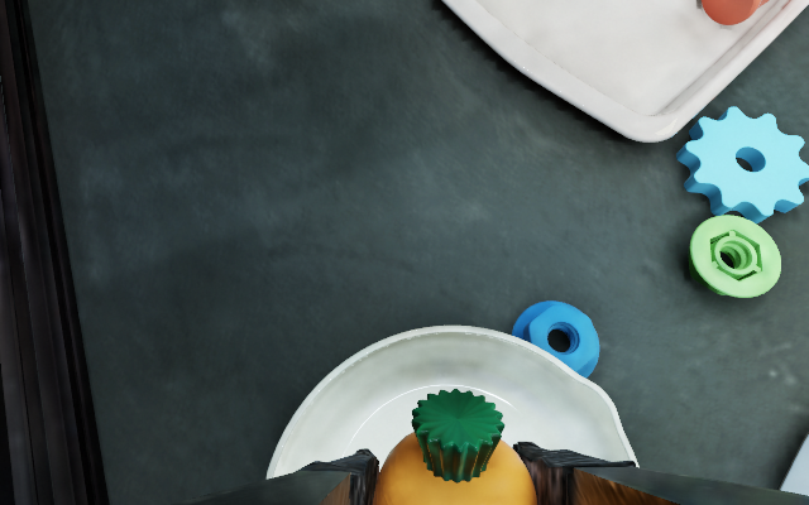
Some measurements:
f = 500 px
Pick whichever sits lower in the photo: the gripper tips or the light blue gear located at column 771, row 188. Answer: The gripper tips are lower in the photo.
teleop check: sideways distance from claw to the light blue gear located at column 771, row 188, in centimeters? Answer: Approximately 14.5 cm right.
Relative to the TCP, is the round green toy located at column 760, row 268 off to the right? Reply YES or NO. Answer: YES
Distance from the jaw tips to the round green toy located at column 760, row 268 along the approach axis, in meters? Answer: The round green toy located at column 760, row 268 is 0.081 m ahead.
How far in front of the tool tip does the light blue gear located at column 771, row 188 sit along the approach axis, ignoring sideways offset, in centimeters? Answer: Roughly 9.9 cm.
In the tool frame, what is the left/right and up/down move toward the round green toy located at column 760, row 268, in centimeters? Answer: Aligning the claw with the round green toy located at column 760, row 268 in the tool frame takes 13.0 cm right and 3.4 cm up.
